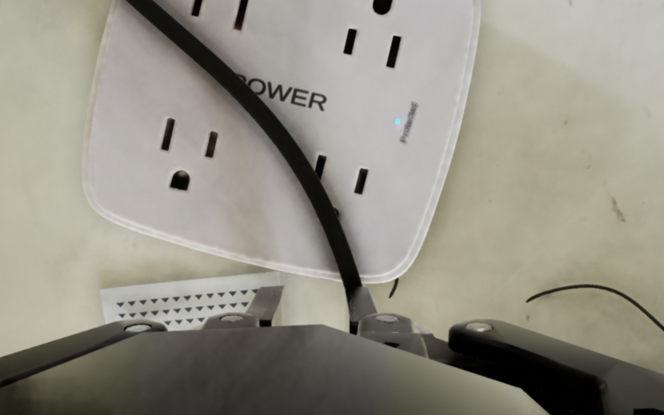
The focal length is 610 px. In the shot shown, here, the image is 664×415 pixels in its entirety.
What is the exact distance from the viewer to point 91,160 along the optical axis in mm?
175

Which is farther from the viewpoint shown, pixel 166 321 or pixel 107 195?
pixel 166 321

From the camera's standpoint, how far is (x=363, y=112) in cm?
17.5

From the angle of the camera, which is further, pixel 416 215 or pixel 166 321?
pixel 166 321

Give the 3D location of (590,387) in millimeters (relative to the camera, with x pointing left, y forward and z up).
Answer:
(-41, 97, -29)

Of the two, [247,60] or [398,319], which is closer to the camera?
[398,319]

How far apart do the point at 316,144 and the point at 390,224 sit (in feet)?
0.103

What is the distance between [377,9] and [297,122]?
0.039 metres

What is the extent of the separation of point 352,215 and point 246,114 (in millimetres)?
42

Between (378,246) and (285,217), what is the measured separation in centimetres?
2.8

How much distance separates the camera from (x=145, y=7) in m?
0.166

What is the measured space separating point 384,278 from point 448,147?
0.043 meters

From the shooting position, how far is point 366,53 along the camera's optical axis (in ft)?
0.570

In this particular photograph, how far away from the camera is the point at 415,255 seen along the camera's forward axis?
18.1 centimetres

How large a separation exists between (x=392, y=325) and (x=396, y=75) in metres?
0.079

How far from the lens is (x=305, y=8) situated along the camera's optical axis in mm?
173

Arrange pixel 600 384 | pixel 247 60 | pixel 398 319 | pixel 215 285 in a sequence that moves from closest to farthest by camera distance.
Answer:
pixel 600 384
pixel 398 319
pixel 247 60
pixel 215 285

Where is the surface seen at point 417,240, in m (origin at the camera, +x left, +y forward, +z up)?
(-0.025, 0.180, -0.010)

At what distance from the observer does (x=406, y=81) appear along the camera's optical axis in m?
0.174

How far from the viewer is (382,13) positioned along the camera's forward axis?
175 mm

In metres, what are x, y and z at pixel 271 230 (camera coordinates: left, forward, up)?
(0.017, 0.177, -0.007)

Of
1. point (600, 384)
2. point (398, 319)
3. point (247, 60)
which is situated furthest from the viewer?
point (247, 60)

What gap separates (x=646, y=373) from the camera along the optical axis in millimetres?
97
